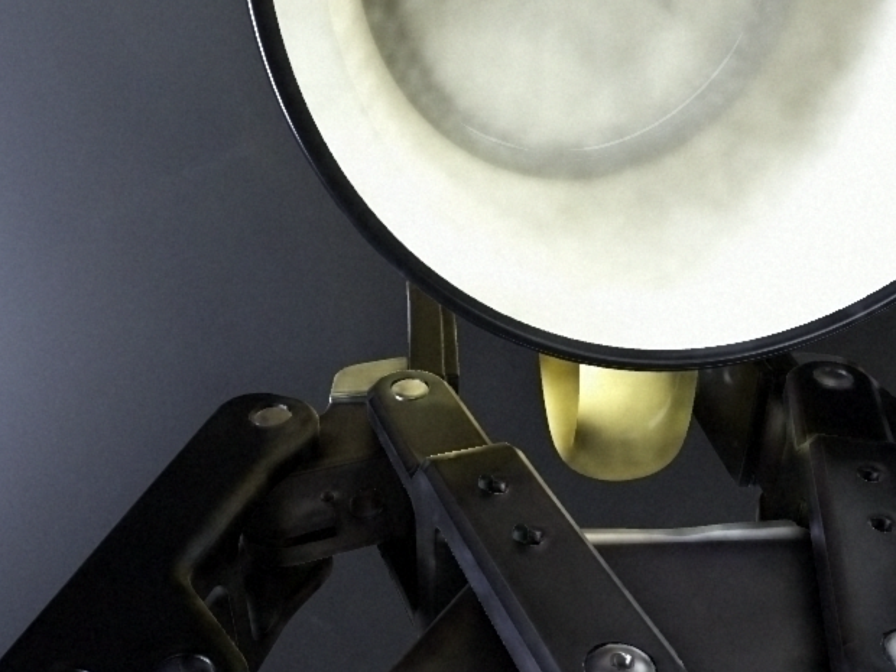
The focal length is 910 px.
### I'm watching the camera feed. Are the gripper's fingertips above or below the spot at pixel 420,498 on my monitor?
above

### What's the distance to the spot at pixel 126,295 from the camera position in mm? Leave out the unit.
192

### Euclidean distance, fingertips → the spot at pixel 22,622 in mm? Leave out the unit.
154

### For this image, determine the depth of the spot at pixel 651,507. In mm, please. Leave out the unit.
221

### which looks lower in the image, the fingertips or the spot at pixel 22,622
the spot at pixel 22,622

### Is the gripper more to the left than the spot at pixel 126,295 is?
no

